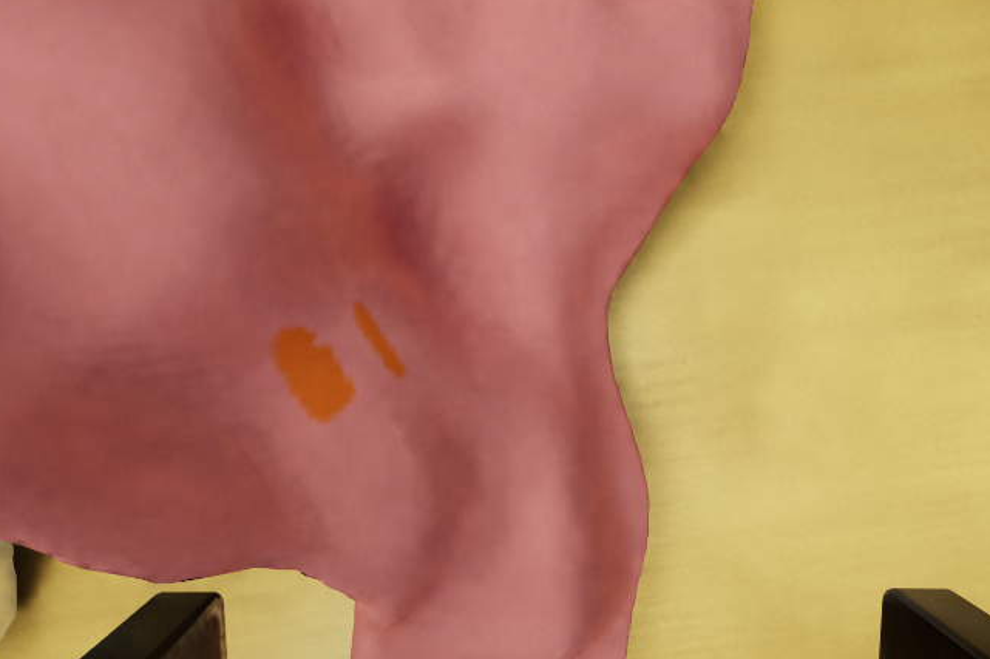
[request] Along the gripper's pointing direction, would point (751,141) lie beyond a 1.2 inches advance? Format: JSON
[reply] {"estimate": true}
[request] Looking down the gripper's axis, how far ahead of the tips is point (382,656), in inches? Format: JSON
[reply] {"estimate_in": 0.5}
[request] the move, not forward, that aims the claw at point (382,656), in inches? Format: JSON Count right and up as positive.
[reply] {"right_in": -1.0, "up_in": -0.5}
[request] Is point (751,141) on the gripper's right or left side? Format: JSON
[reply] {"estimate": "right"}
